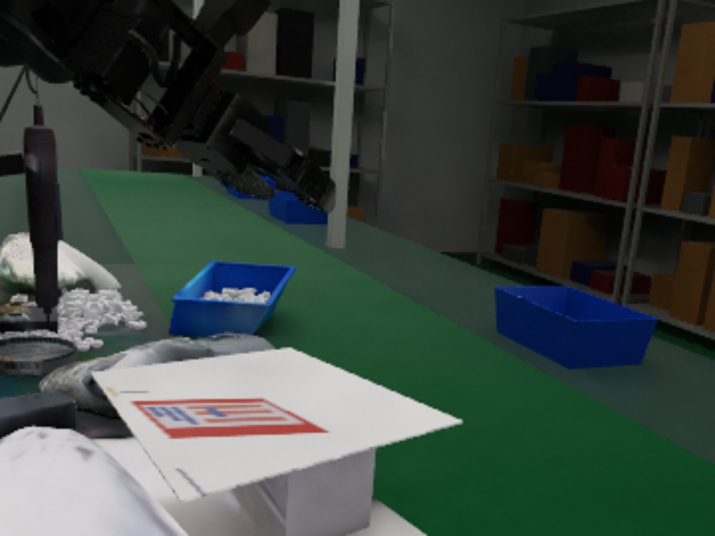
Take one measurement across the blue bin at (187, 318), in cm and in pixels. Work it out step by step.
True size ≈ 14.9 cm
Opposite edges: (174, 296), (275, 303)
Apparent size = √((275 − 174)² + (303 − 296)²) = 101 px
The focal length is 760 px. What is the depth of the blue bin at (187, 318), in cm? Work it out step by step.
Depth = focal length × true size ÷ apparent size = 760 × 14.9 ÷ 101 = 112.1 cm
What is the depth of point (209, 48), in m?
0.66
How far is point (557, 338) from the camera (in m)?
1.19
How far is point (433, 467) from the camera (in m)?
0.79
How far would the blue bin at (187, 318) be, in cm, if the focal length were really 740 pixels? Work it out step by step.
Depth = focal length × true size ÷ apparent size = 740 × 14.9 ÷ 101 = 109.2 cm
